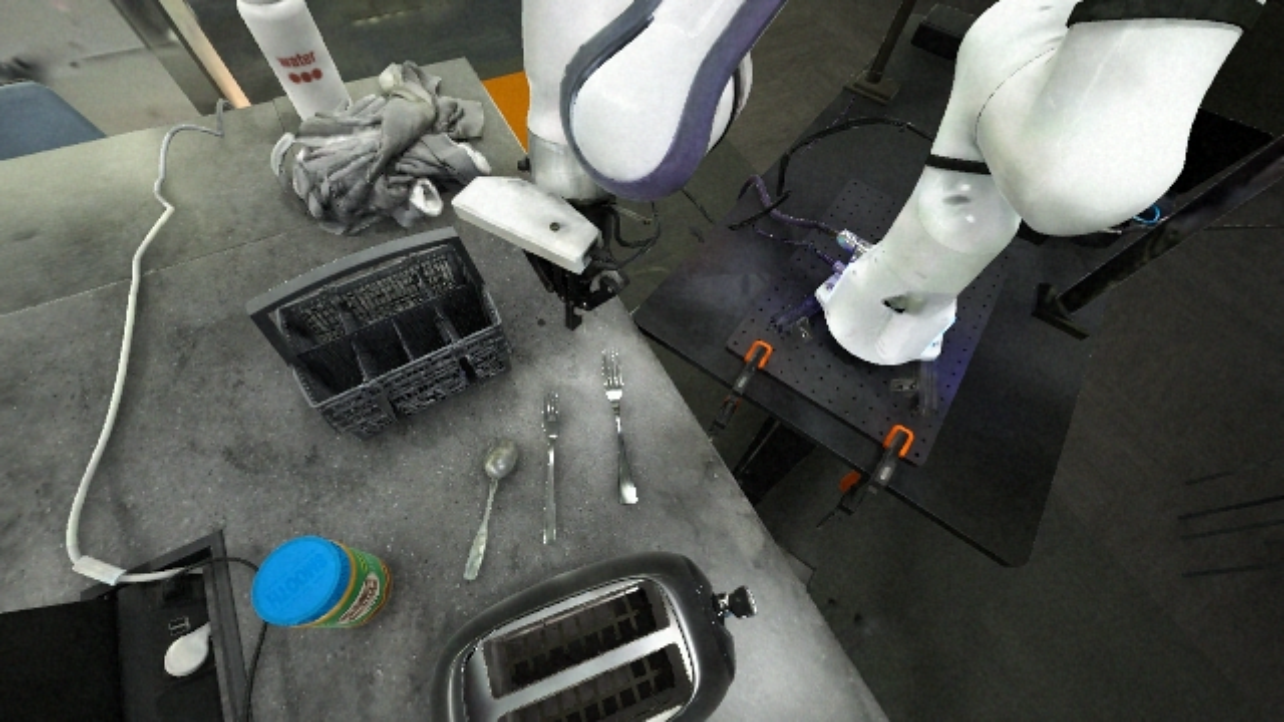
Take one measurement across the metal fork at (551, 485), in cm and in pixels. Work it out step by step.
Physical size ≈ 16.1 cm
Endpoints: (551, 413), (551, 543)
Apparent size = 543 - 413 = 130 px
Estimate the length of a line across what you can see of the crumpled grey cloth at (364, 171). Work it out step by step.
Physical size ≈ 38.0 cm
Endpoints: (300, 212), (474, 102)
Apparent size = √((474 - 300)² + (212 - 102)²) = 206 px
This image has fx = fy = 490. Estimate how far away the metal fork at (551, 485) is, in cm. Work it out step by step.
Depth = focal length × physical size / apparent size = 490 × 16.1 / 130 = 60.7 cm
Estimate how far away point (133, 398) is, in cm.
63.1
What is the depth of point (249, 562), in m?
0.54
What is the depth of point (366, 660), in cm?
51.1
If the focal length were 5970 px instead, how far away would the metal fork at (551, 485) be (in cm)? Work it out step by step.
Depth = focal length × physical size / apparent size = 5970 × 16.1 / 130 = 739.4 cm
